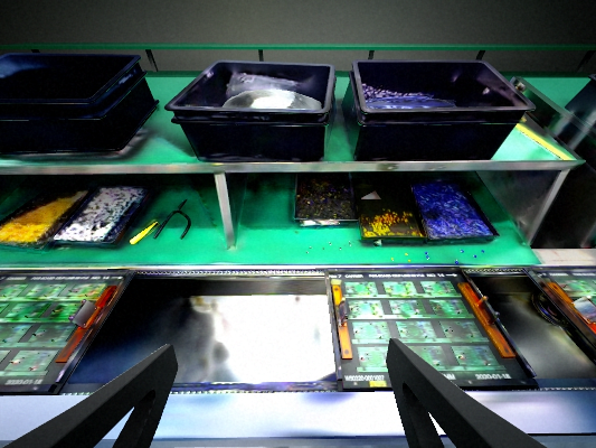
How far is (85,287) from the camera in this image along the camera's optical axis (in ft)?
1.617

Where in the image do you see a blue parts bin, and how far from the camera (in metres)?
(450,202), 0.641 metres

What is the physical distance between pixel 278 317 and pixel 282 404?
22.4cm

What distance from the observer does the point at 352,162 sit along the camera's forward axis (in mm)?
467

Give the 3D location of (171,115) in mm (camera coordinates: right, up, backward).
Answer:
(-323, 275, -577)

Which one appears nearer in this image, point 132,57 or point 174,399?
point 174,399

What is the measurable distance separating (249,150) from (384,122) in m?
0.262

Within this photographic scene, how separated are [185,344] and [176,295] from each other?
0.452ft

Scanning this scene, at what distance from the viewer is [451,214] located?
2.024 ft

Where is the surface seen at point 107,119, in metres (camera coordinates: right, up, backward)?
(-0.372, 0.204, -0.441)

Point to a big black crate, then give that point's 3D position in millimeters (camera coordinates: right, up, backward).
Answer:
(473,119), at (327, 195, -421)

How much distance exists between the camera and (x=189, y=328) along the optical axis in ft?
1.766

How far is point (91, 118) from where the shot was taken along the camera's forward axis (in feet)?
1.367

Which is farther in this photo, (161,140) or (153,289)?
(153,289)

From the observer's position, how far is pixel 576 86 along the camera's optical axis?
678 mm

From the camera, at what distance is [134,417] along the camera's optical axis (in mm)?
77

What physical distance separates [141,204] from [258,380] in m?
0.542

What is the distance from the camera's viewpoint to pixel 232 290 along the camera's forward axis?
0.586 metres

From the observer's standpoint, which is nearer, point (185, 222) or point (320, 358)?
point (320, 358)

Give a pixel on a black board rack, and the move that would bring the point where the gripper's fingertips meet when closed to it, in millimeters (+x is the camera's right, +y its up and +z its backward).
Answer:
[336, 279], offset (93, -72, -415)

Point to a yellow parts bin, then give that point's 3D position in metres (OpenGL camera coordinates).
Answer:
[22, 222], at (-0.721, 0.004, -0.592)
